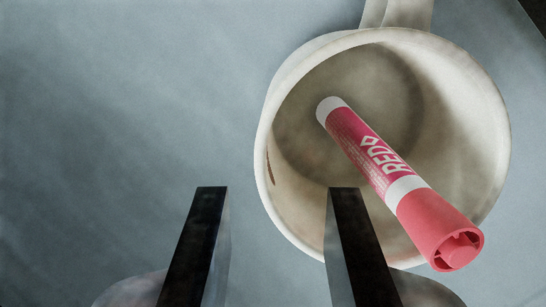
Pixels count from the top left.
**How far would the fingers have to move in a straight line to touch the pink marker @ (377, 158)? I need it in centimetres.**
~7.6cm

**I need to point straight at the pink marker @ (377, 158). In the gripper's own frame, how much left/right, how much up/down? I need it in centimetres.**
4.3cm to the right; 1.6cm down

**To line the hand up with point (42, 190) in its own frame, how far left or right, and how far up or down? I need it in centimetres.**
16.0cm to the left; 8.3cm down

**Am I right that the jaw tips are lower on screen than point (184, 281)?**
no

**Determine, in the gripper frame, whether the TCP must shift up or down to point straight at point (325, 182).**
down

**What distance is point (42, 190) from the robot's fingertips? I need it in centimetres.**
~22.6cm

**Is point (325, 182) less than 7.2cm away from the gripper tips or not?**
no

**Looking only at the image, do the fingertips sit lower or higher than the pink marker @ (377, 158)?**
lower

